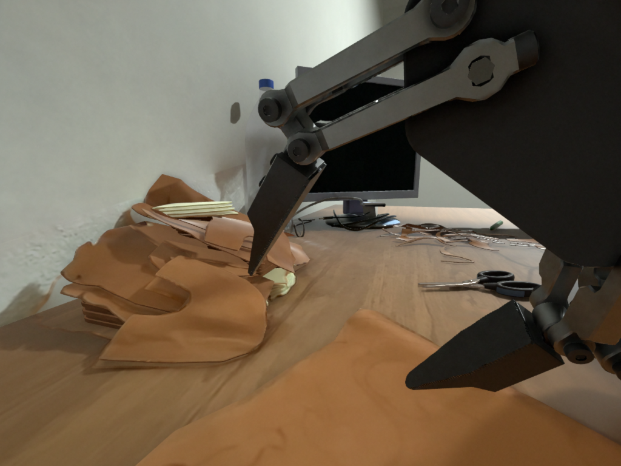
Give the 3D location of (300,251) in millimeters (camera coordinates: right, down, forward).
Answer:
(-16, 30, 445)

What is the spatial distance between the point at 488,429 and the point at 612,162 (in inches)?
5.51

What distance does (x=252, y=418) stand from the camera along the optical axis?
14.8 centimetres

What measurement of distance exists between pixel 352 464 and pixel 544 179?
5.29 inches

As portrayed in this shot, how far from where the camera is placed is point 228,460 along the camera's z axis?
12.6 centimetres

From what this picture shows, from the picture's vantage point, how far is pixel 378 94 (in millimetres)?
727

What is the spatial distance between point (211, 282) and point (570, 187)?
9.60 inches

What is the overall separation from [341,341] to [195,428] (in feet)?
0.369

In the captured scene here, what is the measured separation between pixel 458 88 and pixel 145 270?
0.290 m

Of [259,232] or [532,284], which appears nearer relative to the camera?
[259,232]

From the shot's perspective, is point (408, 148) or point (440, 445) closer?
point (440, 445)

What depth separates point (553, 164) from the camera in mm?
64

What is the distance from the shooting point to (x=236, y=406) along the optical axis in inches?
6.14

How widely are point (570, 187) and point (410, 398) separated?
14.2 centimetres

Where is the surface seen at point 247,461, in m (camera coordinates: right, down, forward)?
(-0.028, 0.103, 0.126)

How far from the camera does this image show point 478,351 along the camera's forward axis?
0.344 feet

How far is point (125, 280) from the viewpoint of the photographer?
0.824 feet

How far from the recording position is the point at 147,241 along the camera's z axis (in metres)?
0.319

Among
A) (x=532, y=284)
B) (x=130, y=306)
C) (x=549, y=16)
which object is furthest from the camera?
(x=532, y=284)

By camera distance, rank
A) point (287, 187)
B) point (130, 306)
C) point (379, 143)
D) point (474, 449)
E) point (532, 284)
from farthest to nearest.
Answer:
point (379, 143), point (532, 284), point (130, 306), point (474, 449), point (287, 187)

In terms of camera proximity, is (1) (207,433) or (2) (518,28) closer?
(2) (518,28)

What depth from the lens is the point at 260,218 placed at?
100mm

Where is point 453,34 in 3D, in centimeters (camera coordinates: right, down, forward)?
(2.8, -3.9, 5.4)
